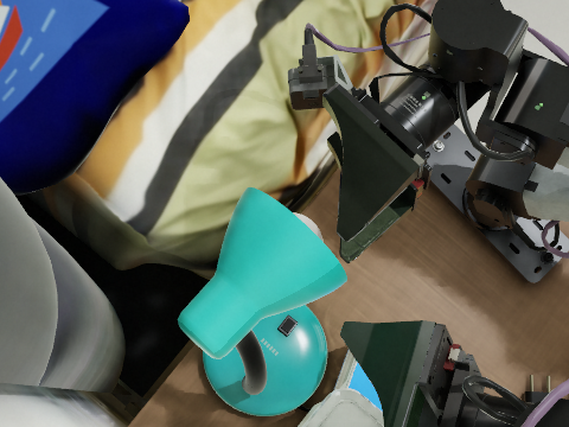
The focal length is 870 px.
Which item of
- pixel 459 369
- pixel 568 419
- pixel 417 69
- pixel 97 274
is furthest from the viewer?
pixel 97 274

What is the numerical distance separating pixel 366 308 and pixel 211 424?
210mm

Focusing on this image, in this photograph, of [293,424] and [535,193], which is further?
[293,424]

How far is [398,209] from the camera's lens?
2.562 ft

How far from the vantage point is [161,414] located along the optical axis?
0.924m

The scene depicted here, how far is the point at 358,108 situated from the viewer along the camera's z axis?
27.69 inches

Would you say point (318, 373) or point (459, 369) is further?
point (318, 373)

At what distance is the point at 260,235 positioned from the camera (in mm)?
683

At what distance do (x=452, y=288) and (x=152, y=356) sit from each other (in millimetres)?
403

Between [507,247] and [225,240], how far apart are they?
408mm

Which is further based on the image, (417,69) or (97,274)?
(97,274)

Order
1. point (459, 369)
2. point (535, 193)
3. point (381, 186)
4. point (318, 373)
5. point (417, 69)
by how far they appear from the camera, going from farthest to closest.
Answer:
point (318, 373) → point (535, 193) → point (417, 69) → point (381, 186) → point (459, 369)

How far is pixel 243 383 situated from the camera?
88.4cm

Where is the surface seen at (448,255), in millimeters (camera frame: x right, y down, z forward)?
(186, 48, 989)

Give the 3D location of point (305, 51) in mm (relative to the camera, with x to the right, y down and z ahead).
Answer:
(18, -142, 766)

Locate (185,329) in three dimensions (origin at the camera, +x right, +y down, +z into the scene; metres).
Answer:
(-0.079, 0.092, 0.691)

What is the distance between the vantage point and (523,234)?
3.201ft

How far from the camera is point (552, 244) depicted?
94.6 cm

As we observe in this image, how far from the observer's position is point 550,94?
0.725 meters

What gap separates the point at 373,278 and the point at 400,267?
0.033 meters

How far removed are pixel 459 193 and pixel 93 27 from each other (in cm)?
44.2

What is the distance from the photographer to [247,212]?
69.7cm

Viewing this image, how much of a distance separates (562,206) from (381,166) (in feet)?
0.797
